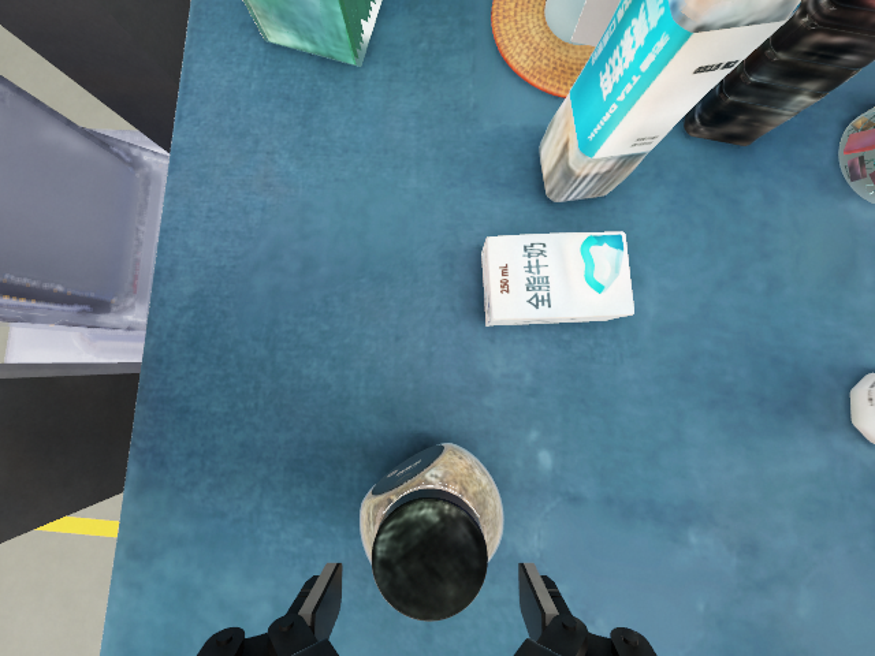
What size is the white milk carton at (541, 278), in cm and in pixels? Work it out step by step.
Actual size ≈ 10.7 cm
Edges: (484, 281), (630, 274)
Size in pixels = sqrt((630 - 484)^2 + (281 - 274)^2) = 146 px
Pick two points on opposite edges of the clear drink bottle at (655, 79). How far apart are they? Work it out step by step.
Actual size ≈ 6.4 cm
Edges: (606, 28), (687, 112)
Size in pixels = sqrt((687 - 606)^2 + (112 - 28)^2) = 117 px
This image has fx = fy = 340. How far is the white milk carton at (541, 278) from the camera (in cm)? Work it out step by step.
Distance = focal length * actual size / size in pixels = 340 * 10.7 / 146 = 24.9 cm
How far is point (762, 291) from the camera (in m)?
0.29
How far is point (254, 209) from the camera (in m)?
0.30
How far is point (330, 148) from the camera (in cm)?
30.8
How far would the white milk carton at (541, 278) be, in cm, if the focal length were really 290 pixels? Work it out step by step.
Distance = focal length * actual size / size in pixels = 290 * 10.7 / 146 = 21.3 cm
